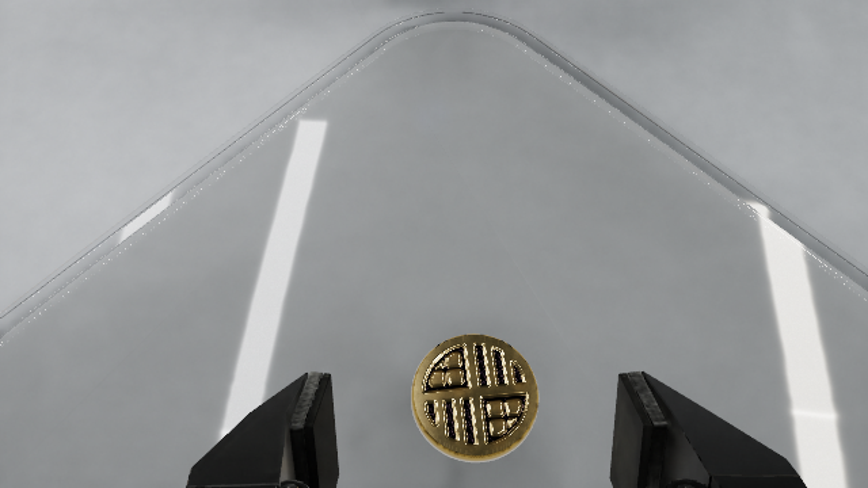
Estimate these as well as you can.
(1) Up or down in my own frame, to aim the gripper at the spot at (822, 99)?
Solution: up
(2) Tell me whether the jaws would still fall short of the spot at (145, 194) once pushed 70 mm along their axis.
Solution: yes
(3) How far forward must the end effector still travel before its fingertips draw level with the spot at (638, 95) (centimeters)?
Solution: approx. 13.6 cm
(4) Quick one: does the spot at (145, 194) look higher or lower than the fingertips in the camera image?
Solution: higher
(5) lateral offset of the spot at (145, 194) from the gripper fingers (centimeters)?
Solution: 11.0 cm to the left
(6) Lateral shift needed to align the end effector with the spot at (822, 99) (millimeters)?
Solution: 137 mm to the right
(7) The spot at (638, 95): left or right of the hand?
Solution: right
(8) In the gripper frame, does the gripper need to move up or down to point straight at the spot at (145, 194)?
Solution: up
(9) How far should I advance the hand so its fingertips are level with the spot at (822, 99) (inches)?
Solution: approx. 5.3 in
